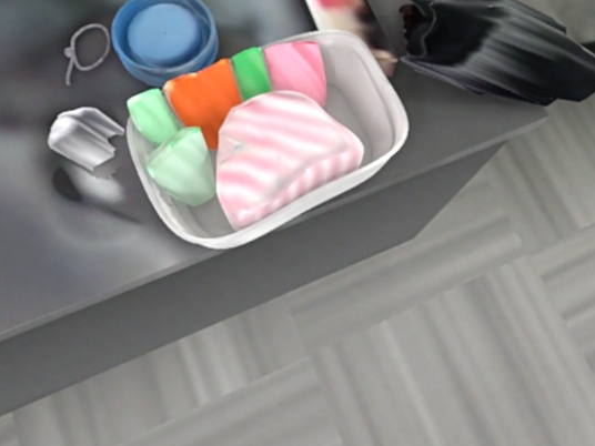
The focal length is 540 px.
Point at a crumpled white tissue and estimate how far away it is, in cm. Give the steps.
Location: (68, 135)
Endpoints: (72, 159), (99, 111)
Apparent span = sqrt((99 - 72)^2 + (159 - 111)^2) = 55 px
Physical span: about 4.8 cm
Depth = focal length * physical span / apparent span = 540 * 4.8 / 55 = 47.1 cm
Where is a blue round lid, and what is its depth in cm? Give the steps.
Location: (148, 37)
Endpoints: (118, 55), (211, 14)
Apparent span = sqrt((211 - 118)^2 + (55 - 14)^2) = 102 px
Physical span: about 9.1 cm
Depth = focal length * physical span / apparent span = 540 * 9.1 / 102 = 48.2 cm
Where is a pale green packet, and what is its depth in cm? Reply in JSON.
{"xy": [147, 113], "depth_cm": 40.6}
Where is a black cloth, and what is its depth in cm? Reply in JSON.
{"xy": [493, 64], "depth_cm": 50.2}
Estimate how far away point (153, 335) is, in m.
0.777
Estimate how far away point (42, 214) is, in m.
0.453
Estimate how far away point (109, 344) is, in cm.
69.2
